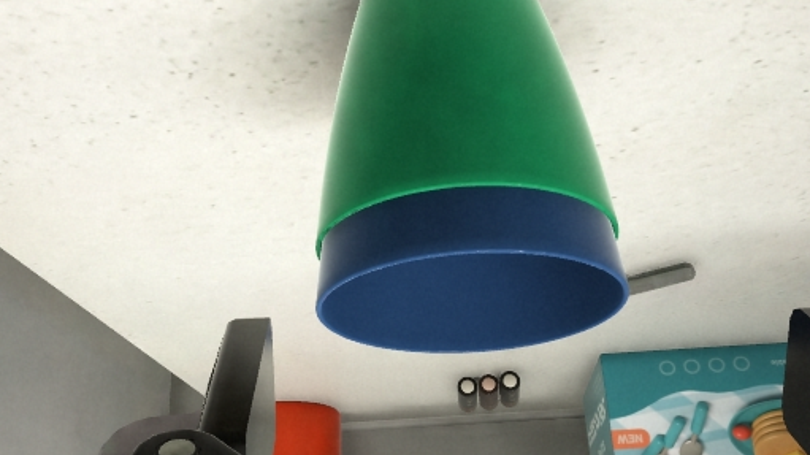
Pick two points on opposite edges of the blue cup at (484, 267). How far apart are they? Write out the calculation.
Physical span ~ 7.1 cm
Opposite edges: (318, 280), (621, 258)
Apparent span = sqrt((621 - 318)**2 + (280 - 258)**2) = 304 px
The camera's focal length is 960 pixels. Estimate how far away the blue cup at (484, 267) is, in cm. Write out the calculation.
Distance from the camera = focal length * physical span / apparent span = 960 * 7.1 / 304 = 22.4 cm
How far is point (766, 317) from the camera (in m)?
0.566
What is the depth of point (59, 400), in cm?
62.6
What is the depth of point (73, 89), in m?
0.329
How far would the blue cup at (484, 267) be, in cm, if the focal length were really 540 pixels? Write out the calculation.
Distance from the camera = focal length * physical span / apparent span = 540 * 7.1 / 304 = 12.6 cm
